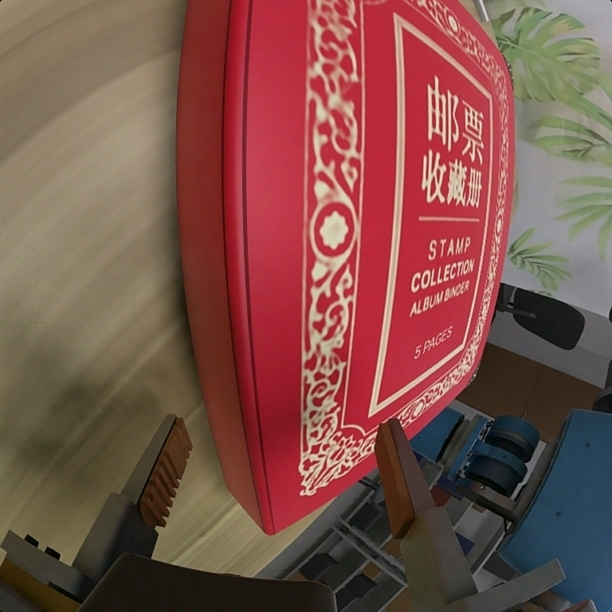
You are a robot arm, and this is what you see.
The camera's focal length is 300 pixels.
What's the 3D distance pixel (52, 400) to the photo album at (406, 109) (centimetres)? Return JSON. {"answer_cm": 19.1}
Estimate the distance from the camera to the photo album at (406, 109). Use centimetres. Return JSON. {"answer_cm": 9.9}
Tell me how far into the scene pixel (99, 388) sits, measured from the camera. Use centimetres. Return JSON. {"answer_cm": 10.3}
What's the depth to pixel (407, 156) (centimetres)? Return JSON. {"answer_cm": 10.7}
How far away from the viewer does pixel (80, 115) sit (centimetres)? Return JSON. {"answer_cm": 6.9}
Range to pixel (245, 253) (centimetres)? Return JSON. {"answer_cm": 7.9}
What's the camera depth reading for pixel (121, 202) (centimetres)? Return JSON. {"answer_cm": 9.2}
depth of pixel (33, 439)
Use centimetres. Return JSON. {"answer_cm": 8.3}
